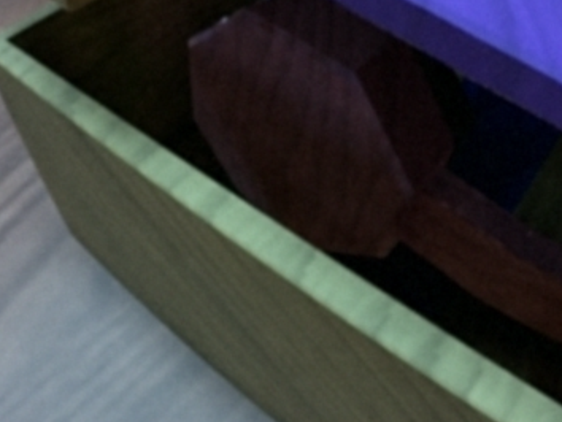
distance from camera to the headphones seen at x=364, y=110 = 0.07 metres
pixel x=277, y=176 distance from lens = 0.09 metres
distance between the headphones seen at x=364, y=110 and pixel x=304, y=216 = 0.03 metres
